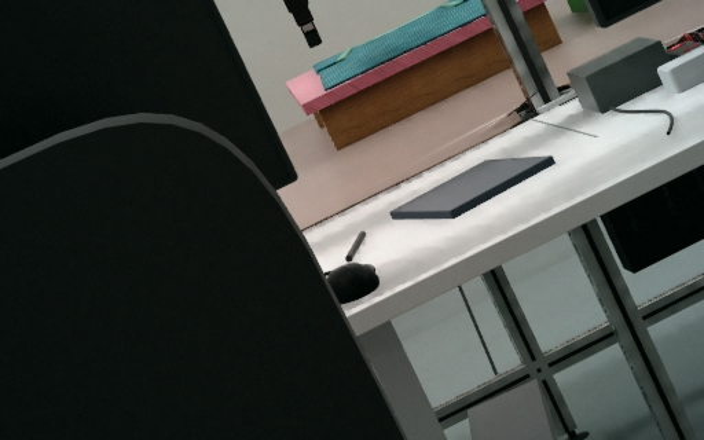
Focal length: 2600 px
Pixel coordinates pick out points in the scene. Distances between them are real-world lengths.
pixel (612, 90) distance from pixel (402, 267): 0.52 m
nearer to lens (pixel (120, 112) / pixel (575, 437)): Pixel (120, 112)
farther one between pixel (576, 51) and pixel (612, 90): Pixel (576, 51)
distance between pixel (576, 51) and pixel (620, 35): 0.08 m
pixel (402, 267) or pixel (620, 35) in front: Pixel (402, 267)
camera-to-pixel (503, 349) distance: 5.77 m
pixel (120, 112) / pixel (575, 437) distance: 2.02 m
